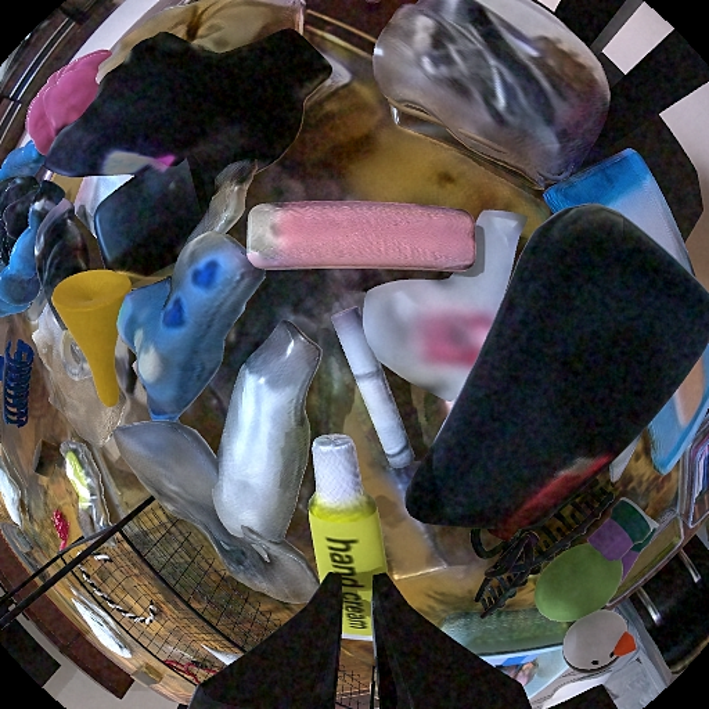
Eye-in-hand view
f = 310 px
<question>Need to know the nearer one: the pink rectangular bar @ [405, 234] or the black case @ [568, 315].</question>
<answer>the black case</answer>
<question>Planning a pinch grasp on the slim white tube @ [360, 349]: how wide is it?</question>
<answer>13 mm</answer>
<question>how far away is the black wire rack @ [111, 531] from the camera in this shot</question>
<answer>121 mm</answer>
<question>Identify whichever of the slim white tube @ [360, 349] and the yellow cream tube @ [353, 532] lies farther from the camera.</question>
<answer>the slim white tube</answer>
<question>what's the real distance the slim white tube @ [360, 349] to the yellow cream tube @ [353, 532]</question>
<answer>78 mm</answer>
